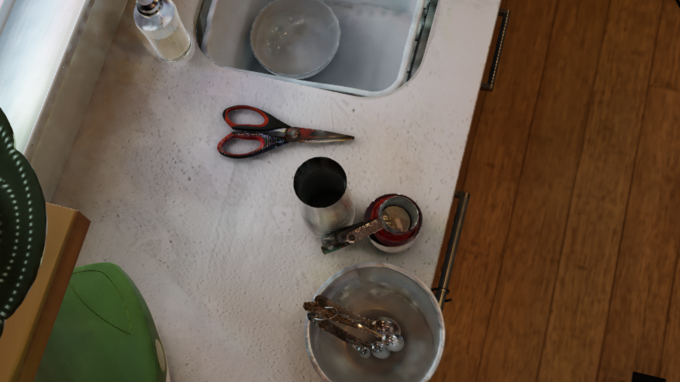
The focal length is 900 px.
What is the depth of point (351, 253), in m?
1.37
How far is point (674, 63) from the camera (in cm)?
238.1
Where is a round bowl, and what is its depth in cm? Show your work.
Location: (299, 30)
Endpoints: (249, 36), (340, 36)
Size in the image = 340 − 249 = 91 px
True size ≈ 16.9 cm
Depth = focal length × true size ÷ size in the image = 900 × 16.9 ÷ 91 = 167.1 cm
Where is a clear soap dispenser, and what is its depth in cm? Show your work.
Location: (167, 31)
Endpoints: (136, 25), (178, 12)
Size in the image = √((178 − 136)² + (25 − 12)²) = 44 px
True size ≈ 6.8 cm
Depth = focal length × true size ÷ size in the image = 900 × 6.8 ÷ 44 = 139.1 cm
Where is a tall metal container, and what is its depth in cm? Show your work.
Location: (317, 191)
Endpoints: (298, 203), (348, 187)
Size in the image = √((348 − 298)² + (203 − 187)²) = 52 px
True size ≈ 7.7 cm
Depth = focal length × true size ÷ size in the image = 900 × 7.7 ÷ 52 = 133.3 cm
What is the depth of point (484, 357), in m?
2.19
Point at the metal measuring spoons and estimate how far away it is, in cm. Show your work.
Location: (392, 333)
Endpoints: (307, 314), (403, 346)
Size in the image = √((403 − 307)² + (346 − 314)²) = 101 px
True size ≈ 15.1 cm
Depth = focal length × true size ÷ size in the image = 900 × 15.1 ÷ 101 = 134.6 cm
